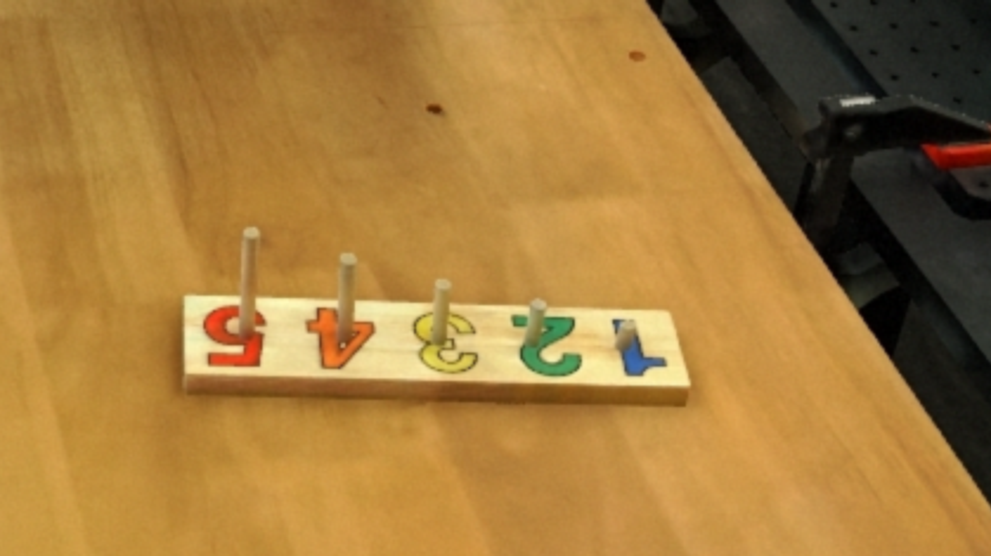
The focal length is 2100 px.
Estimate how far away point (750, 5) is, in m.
1.18
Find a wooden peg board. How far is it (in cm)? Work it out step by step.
Location: (502, 356)
Opposite edges: (182, 310), (673, 323)
Apparent span = sqrt((673 - 182)^2 + (323 - 310)^2) = 491 px
Actual span ≈ 21.5 cm
Depth = focal length * actual span / apparent span = 2100 * 21.5 / 491 = 92.0 cm
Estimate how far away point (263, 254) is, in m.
0.94
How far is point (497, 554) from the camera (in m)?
0.82
